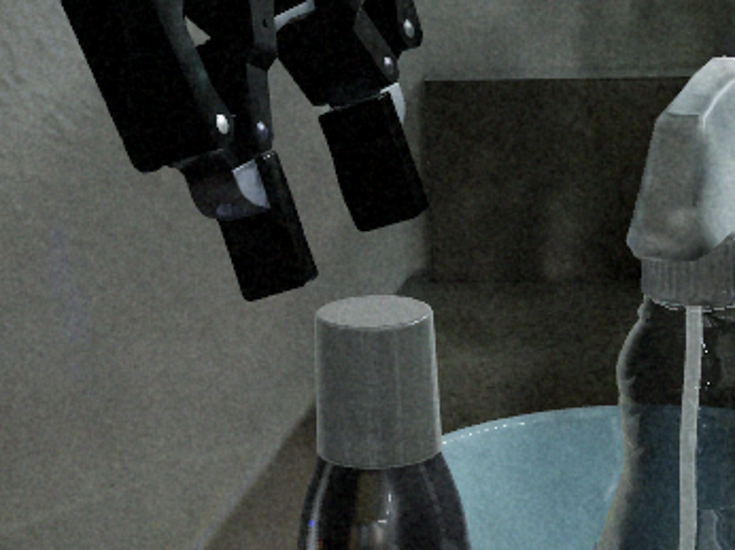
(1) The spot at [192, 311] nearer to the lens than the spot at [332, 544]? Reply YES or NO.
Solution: NO
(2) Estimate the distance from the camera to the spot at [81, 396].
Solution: ~1.91 m
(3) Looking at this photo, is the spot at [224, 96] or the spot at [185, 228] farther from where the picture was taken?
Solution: the spot at [185, 228]
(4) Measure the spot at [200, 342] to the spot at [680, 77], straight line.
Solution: ~0.28 m
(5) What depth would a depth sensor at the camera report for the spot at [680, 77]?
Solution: ~1.81 m
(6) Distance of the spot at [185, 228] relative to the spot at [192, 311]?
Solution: ~0.04 m
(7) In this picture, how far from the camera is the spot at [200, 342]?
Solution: ~1.90 m
